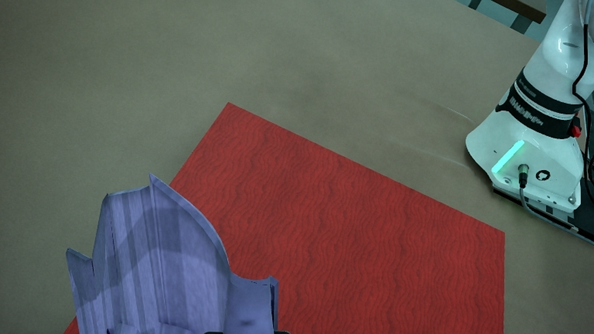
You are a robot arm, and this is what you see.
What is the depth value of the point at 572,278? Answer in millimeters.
1034

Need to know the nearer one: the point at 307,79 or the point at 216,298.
point at 216,298

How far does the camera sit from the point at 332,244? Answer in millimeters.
788

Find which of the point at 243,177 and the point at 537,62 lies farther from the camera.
point at 537,62

